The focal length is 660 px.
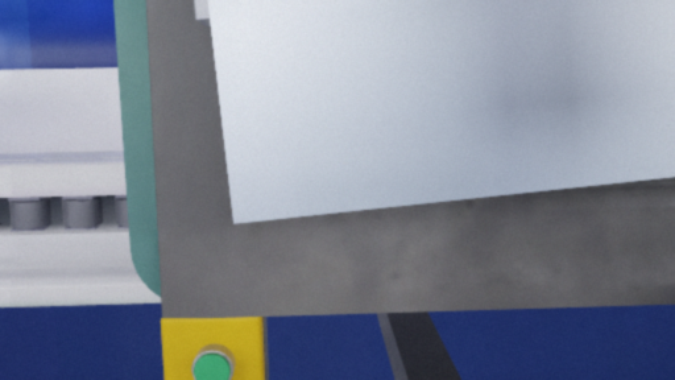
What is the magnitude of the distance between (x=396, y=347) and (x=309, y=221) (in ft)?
0.980

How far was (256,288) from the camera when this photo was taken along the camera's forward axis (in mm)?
346

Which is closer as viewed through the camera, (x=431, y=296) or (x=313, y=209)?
(x=313, y=209)

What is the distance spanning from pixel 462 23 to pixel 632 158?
5.9cm

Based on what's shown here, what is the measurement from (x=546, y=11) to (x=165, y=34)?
8.31 inches

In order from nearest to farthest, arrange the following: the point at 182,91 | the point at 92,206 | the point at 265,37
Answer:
the point at 265,37
the point at 182,91
the point at 92,206

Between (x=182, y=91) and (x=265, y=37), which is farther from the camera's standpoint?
(x=182, y=91)

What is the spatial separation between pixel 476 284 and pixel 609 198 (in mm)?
83

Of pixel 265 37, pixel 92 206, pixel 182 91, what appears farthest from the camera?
pixel 92 206

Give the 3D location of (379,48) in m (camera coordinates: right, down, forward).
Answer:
(0.011, -0.037, 0.171)

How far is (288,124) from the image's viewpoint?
0.567 ft

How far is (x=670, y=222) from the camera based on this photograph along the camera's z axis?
13.70 inches

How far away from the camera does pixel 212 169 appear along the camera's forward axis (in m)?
0.336

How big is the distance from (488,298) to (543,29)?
207mm

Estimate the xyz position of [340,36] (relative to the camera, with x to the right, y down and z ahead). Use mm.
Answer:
(1, -40, 170)

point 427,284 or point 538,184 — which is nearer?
point 538,184

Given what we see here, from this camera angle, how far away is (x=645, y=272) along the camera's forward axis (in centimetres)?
35.2

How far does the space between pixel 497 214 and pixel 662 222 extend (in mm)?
88

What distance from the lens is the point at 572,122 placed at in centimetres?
17.5

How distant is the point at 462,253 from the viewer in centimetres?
34.7

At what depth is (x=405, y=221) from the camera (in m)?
0.343

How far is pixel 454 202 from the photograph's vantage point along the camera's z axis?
342 mm

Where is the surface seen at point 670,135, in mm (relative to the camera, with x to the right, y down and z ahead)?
(89, -15, 177)
